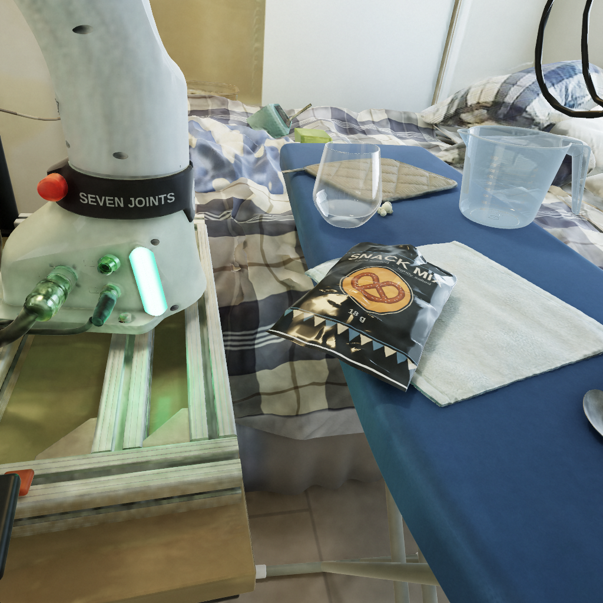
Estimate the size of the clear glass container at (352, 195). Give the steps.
True span ~ 12.0 cm
Opposite edges: (347, 140), (347, 227)
Span in the image = 227 - 140 = 87 px
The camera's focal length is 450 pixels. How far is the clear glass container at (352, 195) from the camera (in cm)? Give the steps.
Depth = focal length * true span / span in the image = 450 * 12.0 / 87 = 62.1 cm
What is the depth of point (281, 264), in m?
0.973
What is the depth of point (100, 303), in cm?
40.1
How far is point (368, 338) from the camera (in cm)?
36.4
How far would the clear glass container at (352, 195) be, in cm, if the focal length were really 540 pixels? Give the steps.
Depth = focal length * true span / span in the image = 540 * 12.0 / 87 = 74.5 cm
